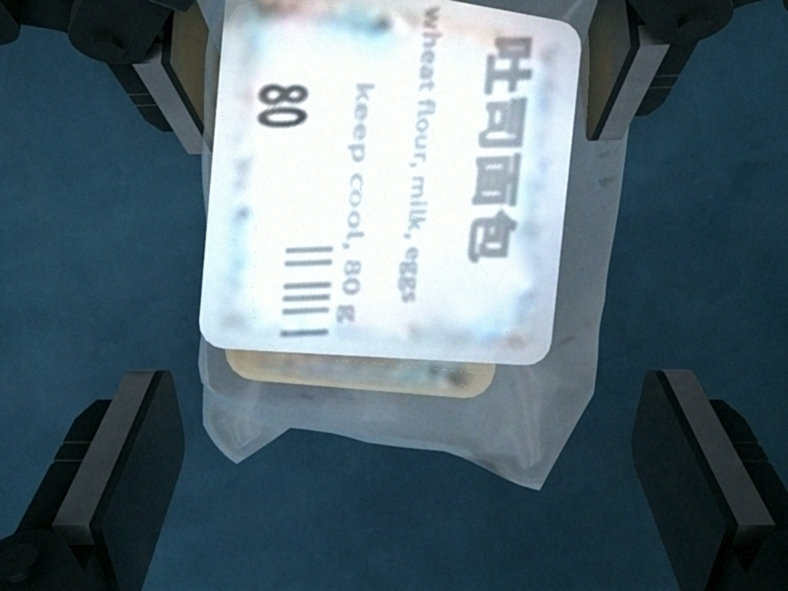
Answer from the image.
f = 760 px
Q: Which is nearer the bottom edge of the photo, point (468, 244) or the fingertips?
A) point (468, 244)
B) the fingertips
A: B) the fingertips
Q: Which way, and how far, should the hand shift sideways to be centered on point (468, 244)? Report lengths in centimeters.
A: Right 1.2cm
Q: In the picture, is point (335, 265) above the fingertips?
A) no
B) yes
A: B) yes
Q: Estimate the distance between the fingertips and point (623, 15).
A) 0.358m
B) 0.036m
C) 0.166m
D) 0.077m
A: D) 0.077m
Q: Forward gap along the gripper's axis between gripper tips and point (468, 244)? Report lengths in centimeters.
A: 1.9cm
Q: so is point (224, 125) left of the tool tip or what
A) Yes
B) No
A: A) Yes
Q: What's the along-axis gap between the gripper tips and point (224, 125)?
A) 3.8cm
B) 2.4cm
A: B) 2.4cm
